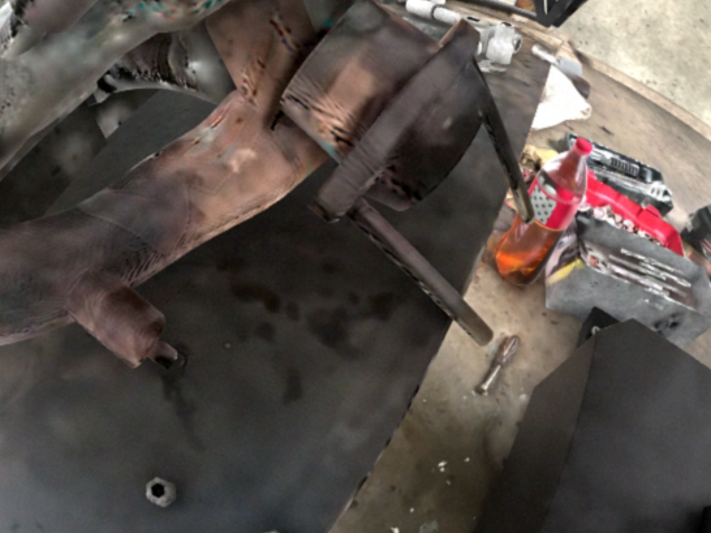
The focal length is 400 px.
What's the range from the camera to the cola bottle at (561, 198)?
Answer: 63.5 centimeters
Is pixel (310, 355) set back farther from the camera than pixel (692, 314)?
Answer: nope
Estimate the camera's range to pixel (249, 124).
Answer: 14.1 centimeters
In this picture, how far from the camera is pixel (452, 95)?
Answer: 11.1 centimeters
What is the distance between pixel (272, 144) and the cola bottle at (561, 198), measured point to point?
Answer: 63.3 centimeters
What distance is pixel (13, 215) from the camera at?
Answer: 12.5 centimeters
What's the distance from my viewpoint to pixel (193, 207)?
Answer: 12.9 centimeters
